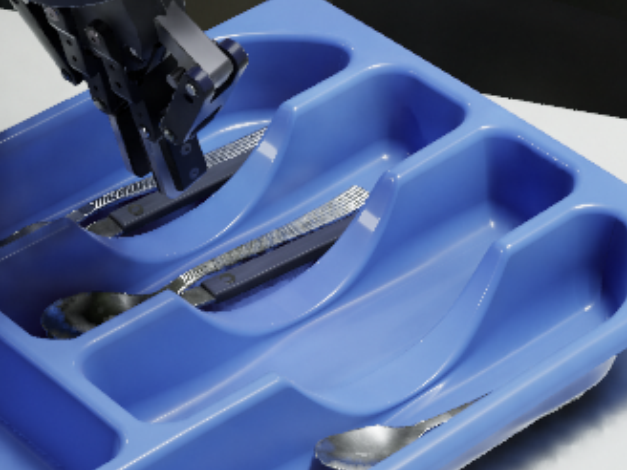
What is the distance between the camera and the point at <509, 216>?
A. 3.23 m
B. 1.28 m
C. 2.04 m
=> B. 1.28 m
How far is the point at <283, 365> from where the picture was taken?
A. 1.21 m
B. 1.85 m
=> A. 1.21 m
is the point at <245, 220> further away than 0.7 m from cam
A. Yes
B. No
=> A. Yes
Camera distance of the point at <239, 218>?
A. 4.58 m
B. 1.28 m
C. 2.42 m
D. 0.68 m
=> B. 1.28 m
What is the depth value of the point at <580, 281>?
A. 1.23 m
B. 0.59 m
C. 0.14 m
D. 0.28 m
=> A. 1.23 m
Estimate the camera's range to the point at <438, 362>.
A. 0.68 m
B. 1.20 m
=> B. 1.20 m
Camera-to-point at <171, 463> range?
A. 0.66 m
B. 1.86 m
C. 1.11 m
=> C. 1.11 m
